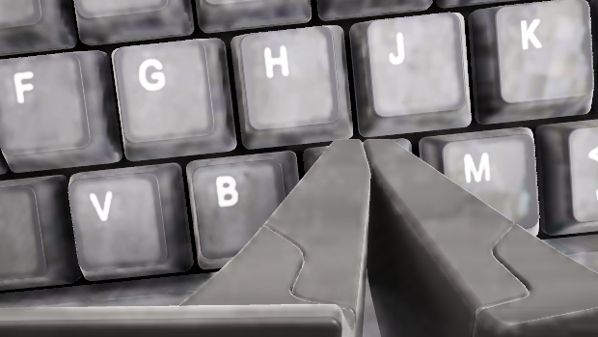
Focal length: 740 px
The scene depth at the spot at pixel (35, 303) is one hundred seventeen millimetres.
The 3D distance between the spot at pixel (574, 299) and the spot at pixel (69, 61) comes to eighty millimetres.
Looking at the spot at pixel (574, 299) and the spot at pixel (504, 69), the camera sits closer to the spot at pixel (574, 299).
The distance from the camera to the spot at pixel (142, 174) comes out to one hundred thirteen millimetres.
Out of the spot at pixel (69, 61) and the spot at pixel (236, 270), the one further from the camera is the spot at pixel (69, 61).
In camera coordinates, the spot at pixel (128, 176) has a depth of one hundred thirteen millimetres.
